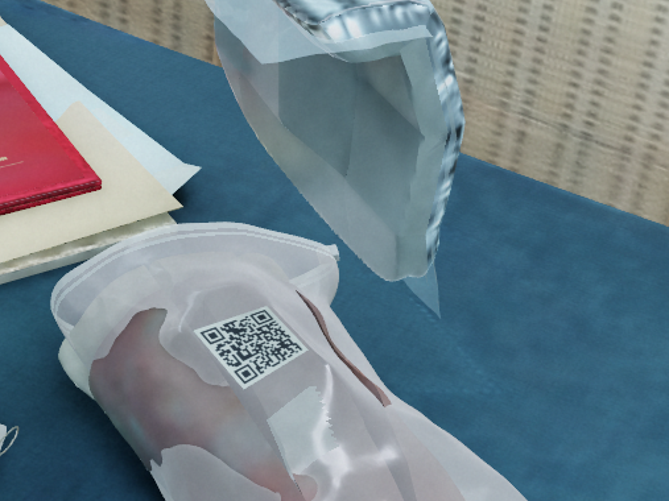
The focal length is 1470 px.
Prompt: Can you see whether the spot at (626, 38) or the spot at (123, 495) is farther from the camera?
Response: Of the spot at (626, 38) and the spot at (123, 495), the more distant from the viewpoint is the spot at (626, 38).

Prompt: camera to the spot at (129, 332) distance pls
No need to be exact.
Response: Seen from the camera, the spot at (129, 332) lies at a depth of 75 cm.

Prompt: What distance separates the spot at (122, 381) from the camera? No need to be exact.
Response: By my estimate, the spot at (122, 381) is 74 cm from the camera.

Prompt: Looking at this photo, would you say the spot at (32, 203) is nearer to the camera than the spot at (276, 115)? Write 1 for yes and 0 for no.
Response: 0

